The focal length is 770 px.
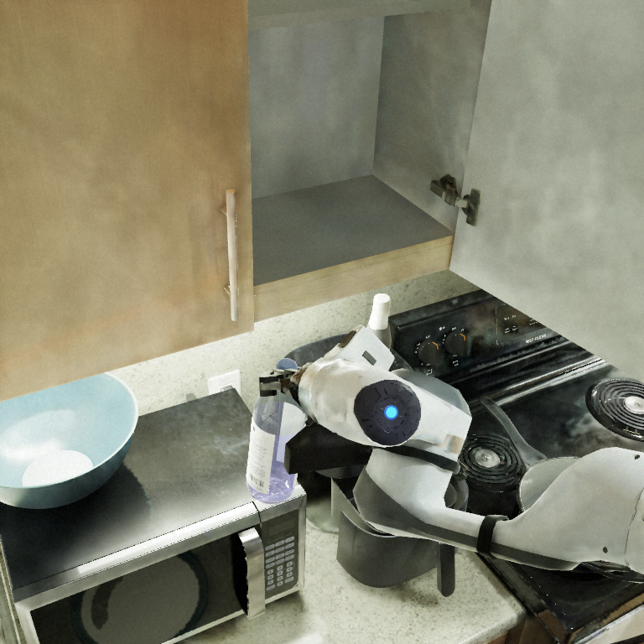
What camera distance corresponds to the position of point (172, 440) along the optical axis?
4.615ft

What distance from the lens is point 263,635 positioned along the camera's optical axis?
139.9 centimetres

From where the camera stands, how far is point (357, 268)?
1238mm

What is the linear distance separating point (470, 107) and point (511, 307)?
2.187 feet

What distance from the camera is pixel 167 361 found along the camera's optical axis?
4.942 feet

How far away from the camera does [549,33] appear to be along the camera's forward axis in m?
1.036

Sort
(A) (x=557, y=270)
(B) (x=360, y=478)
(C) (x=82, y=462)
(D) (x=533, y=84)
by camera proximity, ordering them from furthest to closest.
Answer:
(C) (x=82, y=462), (A) (x=557, y=270), (D) (x=533, y=84), (B) (x=360, y=478)

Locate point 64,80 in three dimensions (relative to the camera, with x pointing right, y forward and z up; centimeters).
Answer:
(-28.3, 84.7, 26.7)

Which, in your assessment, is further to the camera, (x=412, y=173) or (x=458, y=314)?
(x=458, y=314)

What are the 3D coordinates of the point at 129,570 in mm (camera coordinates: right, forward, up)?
(-298, 1190, -385)

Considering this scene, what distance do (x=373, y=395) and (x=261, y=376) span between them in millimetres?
260

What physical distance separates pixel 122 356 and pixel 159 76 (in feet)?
1.287

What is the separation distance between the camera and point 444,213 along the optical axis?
133.2 centimetres

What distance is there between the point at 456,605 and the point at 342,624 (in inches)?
8.80

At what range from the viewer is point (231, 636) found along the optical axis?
139.6cm

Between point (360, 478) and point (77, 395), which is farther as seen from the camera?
point (77, 395)

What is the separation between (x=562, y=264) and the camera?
1142 millimetres

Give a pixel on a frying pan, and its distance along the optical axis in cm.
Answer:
(499, 415), 168.6 cm
